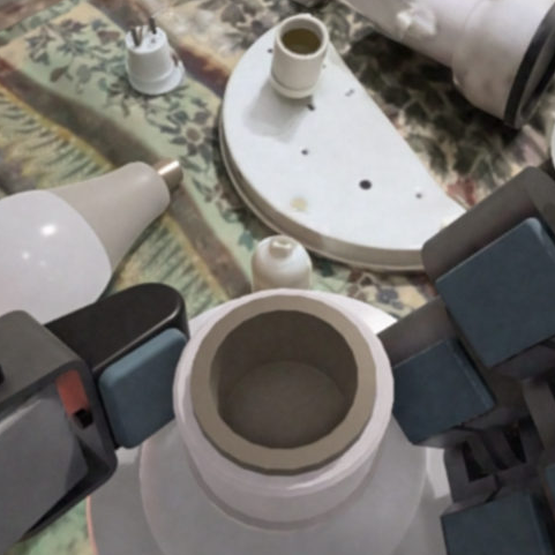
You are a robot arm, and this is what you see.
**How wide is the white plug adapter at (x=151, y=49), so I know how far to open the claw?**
4.0 centimeters, roughly.

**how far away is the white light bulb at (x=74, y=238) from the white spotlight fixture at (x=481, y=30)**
Roughly 32.3 centimeters.

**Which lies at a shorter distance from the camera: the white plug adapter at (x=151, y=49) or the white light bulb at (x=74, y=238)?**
The white light bulb, I think.

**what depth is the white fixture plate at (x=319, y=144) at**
48.6 centimeters.

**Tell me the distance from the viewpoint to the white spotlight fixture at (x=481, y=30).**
47.5 centimeters from the camera.

